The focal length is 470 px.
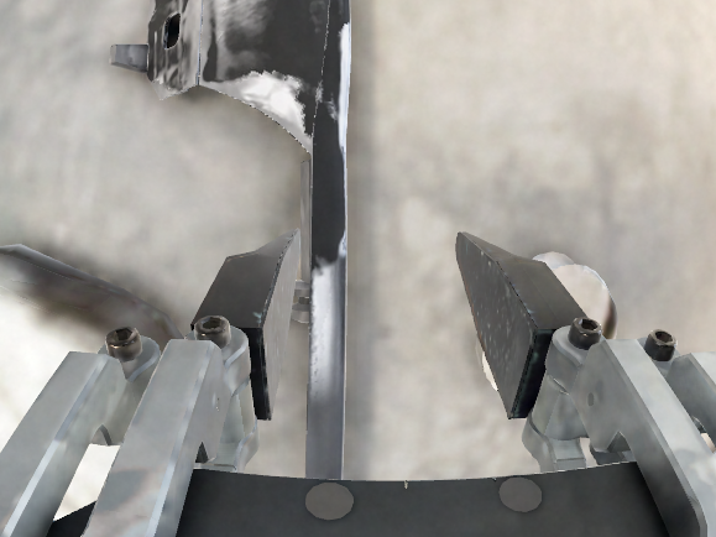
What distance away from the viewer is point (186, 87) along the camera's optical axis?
162mm

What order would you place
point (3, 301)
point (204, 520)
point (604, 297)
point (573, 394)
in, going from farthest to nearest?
point (604, 297), point (3, 301), point (573, 394), point (204, 520)

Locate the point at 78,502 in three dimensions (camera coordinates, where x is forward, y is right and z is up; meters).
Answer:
(0.157, -0.114, -0.100)

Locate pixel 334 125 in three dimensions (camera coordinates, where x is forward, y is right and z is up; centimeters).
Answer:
(17.8, -0.9, 5.5)

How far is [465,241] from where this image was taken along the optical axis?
0.121m

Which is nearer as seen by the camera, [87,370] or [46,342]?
[87,370]

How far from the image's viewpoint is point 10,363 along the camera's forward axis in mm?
147

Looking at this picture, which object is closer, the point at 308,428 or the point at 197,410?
the point at 197,410

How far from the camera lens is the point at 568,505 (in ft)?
0.135

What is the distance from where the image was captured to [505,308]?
8.9 centimetres

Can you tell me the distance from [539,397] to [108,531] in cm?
6.5

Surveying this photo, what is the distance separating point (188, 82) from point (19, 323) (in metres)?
0.115

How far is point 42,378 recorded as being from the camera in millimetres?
152

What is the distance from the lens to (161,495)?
34mm

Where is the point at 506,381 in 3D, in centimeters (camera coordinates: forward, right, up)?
(8.6, 2.8, -2.2)

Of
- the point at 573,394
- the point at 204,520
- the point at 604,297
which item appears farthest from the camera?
the point at 604,297

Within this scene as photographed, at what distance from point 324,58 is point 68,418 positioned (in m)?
0.165

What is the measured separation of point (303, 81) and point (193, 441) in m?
0.155

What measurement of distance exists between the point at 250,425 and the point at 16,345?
0.139m

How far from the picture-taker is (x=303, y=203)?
0.642ft

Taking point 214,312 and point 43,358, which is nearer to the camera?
point 214,312

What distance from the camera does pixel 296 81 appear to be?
6.67 inches
